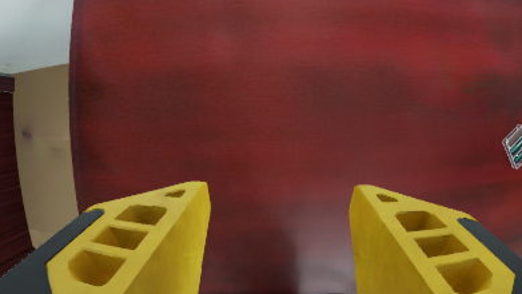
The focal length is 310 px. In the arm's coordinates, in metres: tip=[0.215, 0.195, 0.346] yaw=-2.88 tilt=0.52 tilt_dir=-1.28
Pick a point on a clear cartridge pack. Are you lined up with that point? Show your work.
Clear cartridge pack: pixel (509, 143)
Going straight down, the gripper lands at: (281, 132)
Offset right in the image ≈ 0.333 m
Offset up in the image ≈ -0.014 m
Image right, in the arm's axes = (cos(yaw), sin(yaw)) = (cos(-2.88), sin(-2.88)) = (-0.966, -0.259)
Image up, in the arm's axes = (-sin(yaw), cos(yaw)) = (0.259, -0.966)
Move = offset right * image right + offset up * image up = 0.333 * (-0.966, -0.259) + (-0.014) * (0.259, -0.966) = (-0.325, -0.073) m
Target = tip + move = (0.215, 0.195) + (-0.325, -0.073) = (-0.110, 0.122) m
Distance to move = sqrt((-0.325)^2 + (-0.073)^2) = 0.333 m
Lined up (within 0.02 m)? 0.333 >= 0.02, so no
